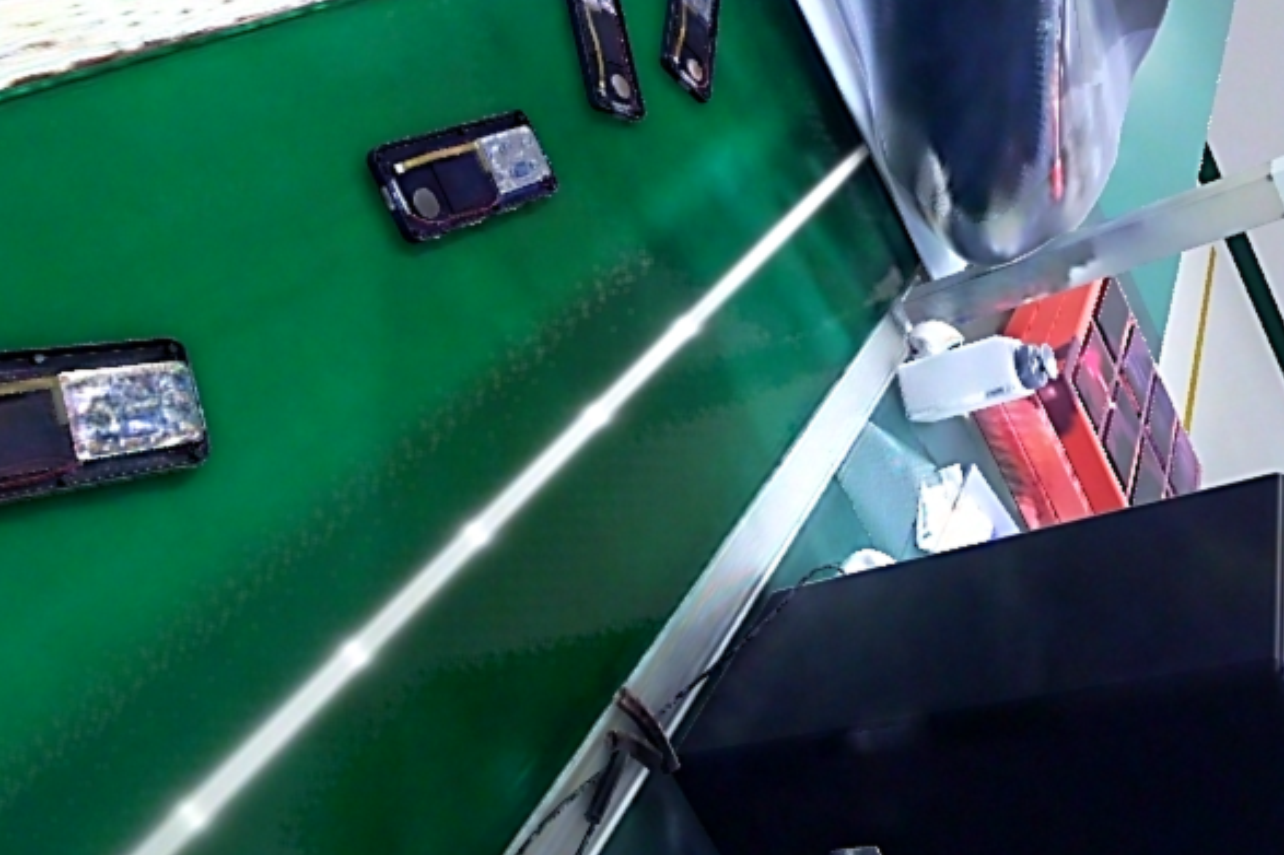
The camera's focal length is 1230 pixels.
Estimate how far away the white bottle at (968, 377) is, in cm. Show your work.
Actual size ≈ 10.2 cm
Edges: (903, 395), (1014, 365)
Size in pixels = √((1014 - 903)² + (395 - 365)²) = 115 px
Distance from the camera = focal length · actual size / size in pixels = 1230 · 10.2 / 115 = 109.1 cm
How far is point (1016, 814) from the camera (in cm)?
59.9
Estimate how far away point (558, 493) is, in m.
0.684
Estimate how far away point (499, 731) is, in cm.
59.7
